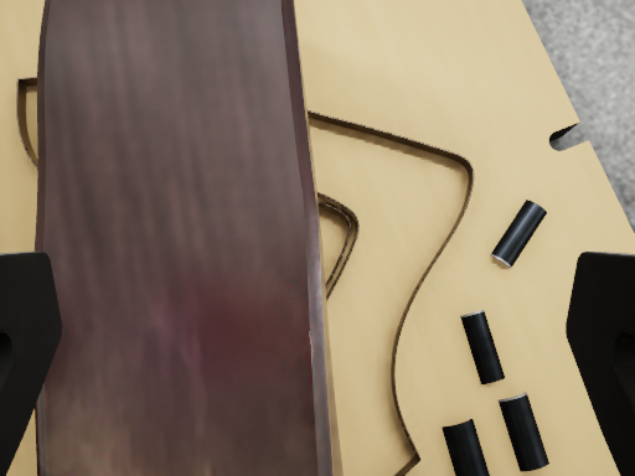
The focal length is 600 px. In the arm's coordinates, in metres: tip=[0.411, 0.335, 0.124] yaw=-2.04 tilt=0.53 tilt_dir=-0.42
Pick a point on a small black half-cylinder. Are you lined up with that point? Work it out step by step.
Small black half-cylinder: pixel (486, 365)
Going straight down, the gripper lands at: (319, 301)
Offset right in the picture ≈ 0.056 m
Offset up in the picture ≈ -0.019 m
Picture right, in the arm's axes = (cos(yaw), sin(yaw)) = (cos(-2.04), sin(-2.04)) = (-0.452, -0.892)
Picture up, in the arm's axes = (-sin(yaw), cos(yaw)) = (0.892, -0.452)
Move = offset right × picture right + offset up × picture up = 0.056 × (-0.452, -0.892) + (-0.019) × (0.892, -0.452) = (-0.042, -0.041) m
New position = tip + move = (0.411, 0.335) + (-0.042, -0.041) = (0.369, 0.294) m
Length of the move = √((-0.042)² + (-0.041)²) = 0.059 m
Lined up (within 0.02 m)? 0.059 ≥ 0.02, so no
